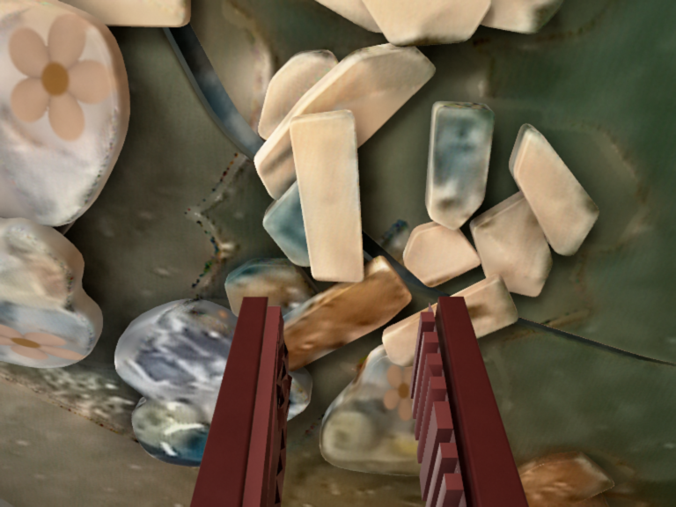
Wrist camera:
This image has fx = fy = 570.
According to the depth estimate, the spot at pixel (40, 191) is 11.7 centimeters from the camera.
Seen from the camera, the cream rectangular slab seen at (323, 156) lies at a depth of 11.6 centimeters.
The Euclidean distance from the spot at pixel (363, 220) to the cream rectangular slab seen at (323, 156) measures 2.5 centimeters.
